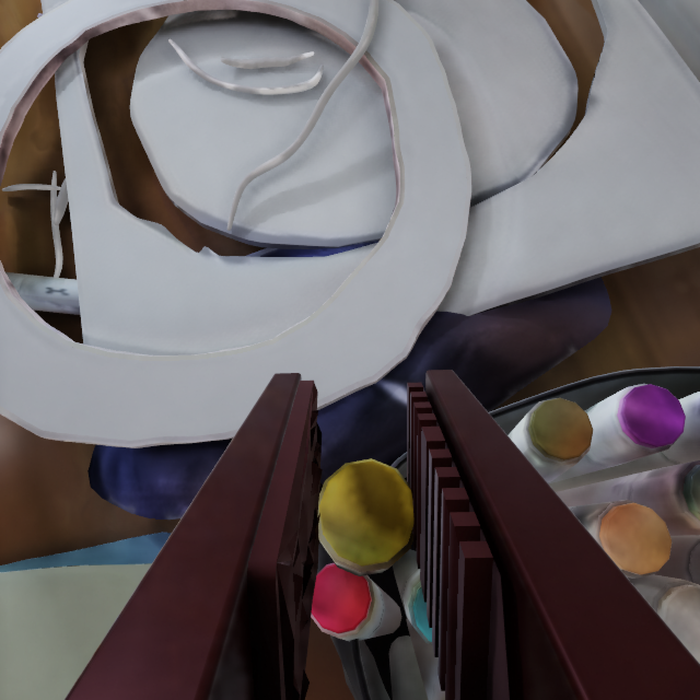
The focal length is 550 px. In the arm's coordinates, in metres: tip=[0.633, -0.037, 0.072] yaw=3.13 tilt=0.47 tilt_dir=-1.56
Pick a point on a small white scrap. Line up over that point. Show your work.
Small white scrap: at (282, 62)
Going straight down, the gripper lands at: (364, 459)
Offset right in the image ≈ -0.035 m
Offset up in the image ≈ 0.201 m
Image right, in the arm's axes = (cos(yaw), sin(yaw)) = (cos(3.13), sin(3.13)) = (-1.000, 0.012)
Image up, in the arm's axes = (-sin(yaw), cos(yaw)) = (-0.012, -1.000)
Move = offset right · image right + offset up · image up = -0.035 · (-1.000, 0.012) + 0.201 · (-0.012, -1.000) = (0.033, -0.201) m
New position = tip + move = (0.633, -0.037) + (0.033, -0.201) = (0.666, -0.238) m
Length of the move = √(0.033² + (-0.201)²) = 0.204 m
Lined up to begin with (within 0.02 m)? 0.204 ≥ 0.02, so no
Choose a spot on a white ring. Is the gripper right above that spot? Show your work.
White ring: at (363, 329)
Going straight down, the gripper lands at: (364, 459)
Offset right in the image ≈ 0.001 m
Offset up in the image ≈ 0.050 m
Image right, in the arm's axes = (cos(yaw), sin(yaw)) = (cos(3.13), sin(3.13)) = (-1.000, 0.012)
Image up, in the arm's axes = (-sin(yaw), cos(yaw)) = (-0.012, -1.000)
Move = offset right · image right + offset up · image up = 0.001 · (-1.000, 0.012) + 0.050 · (-0.012, -1.000) = (-0.002, -0.050) m
New position = tip + move = (0.633, -0.037) + (-0.002, -0.050) = (0.631, -0.087) m
Length of the move = √((-0.002)² + (-0.050)²) = 0.050 m
Lined up (within 0.02 m)? 0.050 ≥ 0.02, so no
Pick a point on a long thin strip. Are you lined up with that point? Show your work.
Long thin strip: at (364, 44)
Going straight down, the gripper lands at: (364, 459)
Offset right in the image ≈ 0.007 m
Offset up in the image ≈ 0.192 m
Image right, in the arm's axes = (cos(yaw), sin(yaw)) = (cos(3.13), sin(3.13)) = (-1.000, 0.012)
Image up, in the arm's axes = (-sin(yaw), cos(yaw)) = (-0.012, -1.000)
Move = offset right · image right + offset up · image up = 0.007 · (-1.000, 0.012) + 0.192 · (-0.012, -1.000) = (-0.009, -0.192) m
New position = tip + move = (0.633, -0.037) + (-0.009, -0.192) = (0.624, -0.229) m
Length of the move = √((-0.009)² + (-0.192)²) = 0.192 m
Lined up (within 0.02 m)? 0.192 ≥ 0.02, so no
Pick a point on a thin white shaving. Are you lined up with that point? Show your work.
Thin white shaving: at (54, 195)
Going straight down, the gripper lands at: (364, 459)
Offset right in the image ≈ -0.159 m
Offset up in the image ≈ 0.141 m
Image right, in the arm's axes = (cos(yaw), sin(yaw)) = (cos(3.13), sin(3.13)) = (-1.000, 0.012)
Image up, in the arm's axes = (-sin(yaw), cos(yaw)) = (-0.012, -1.000)
Move = offset right · image right + offset up · image up = -0.159 · (-1.000, 0.012) + 0.141 · (-0.012, -1.000) = (0.157, -0.143) m
New position = tip + move = (0.633, -0.037) + (0.157, -0.143) = (0.790, -0.180) m
Length of the move = √(0.157² + (-0.143)²) = 0.212 m
Lined up (within 0.02 m)? 0.212 ≥ 0.02, so no
